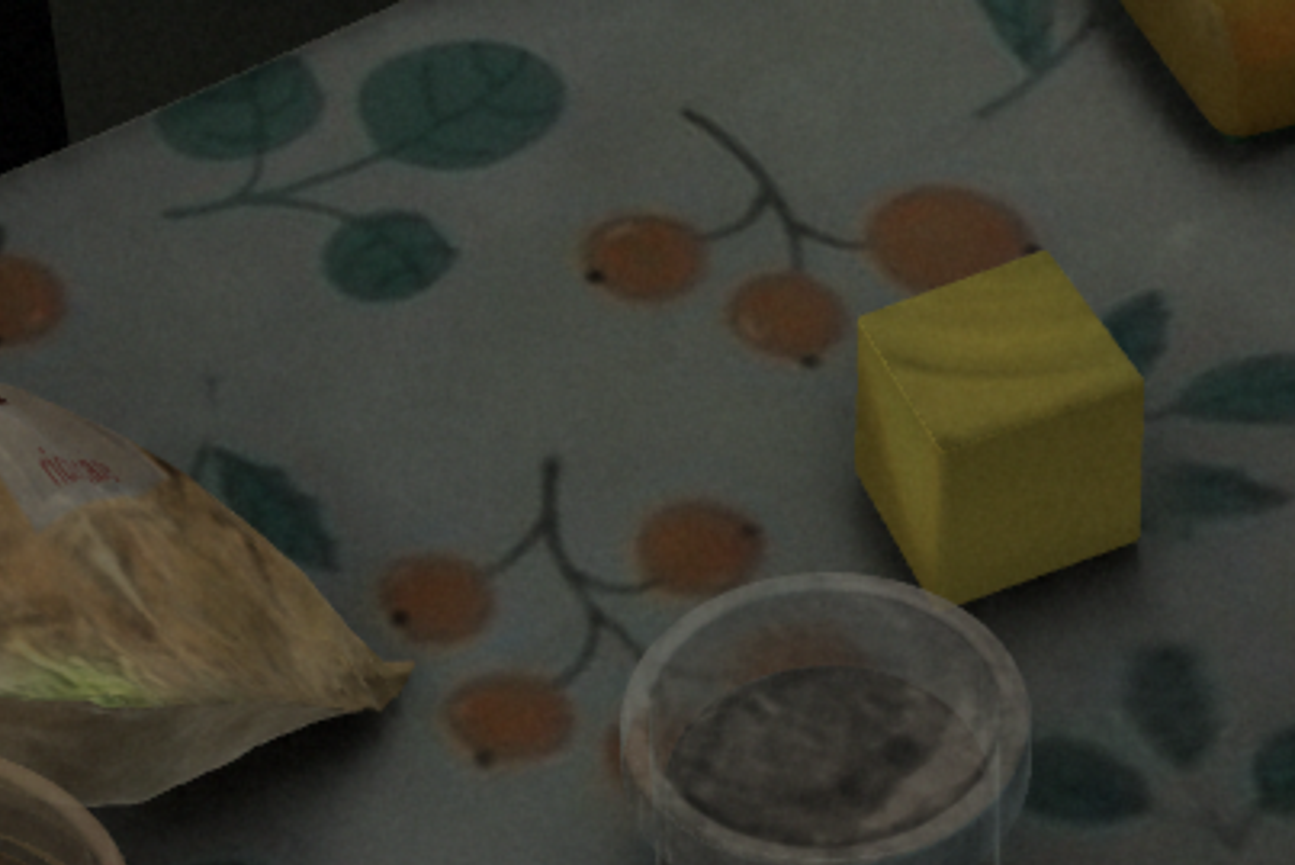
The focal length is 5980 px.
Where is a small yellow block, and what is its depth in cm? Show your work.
Pixel: (1004, 426)
Opposite edges: (948, 283), (1052, 571)
Size in the image = √((1052 - 948)² + (571 - 283)²) = 306 px
Real size ≈ 4.7 cm
Distance = focal length × real size / size in the image = 5980 × 4.7 / 306 = 91.8 cm
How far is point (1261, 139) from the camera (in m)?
0.990
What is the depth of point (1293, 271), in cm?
96.7
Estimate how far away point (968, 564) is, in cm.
91.1
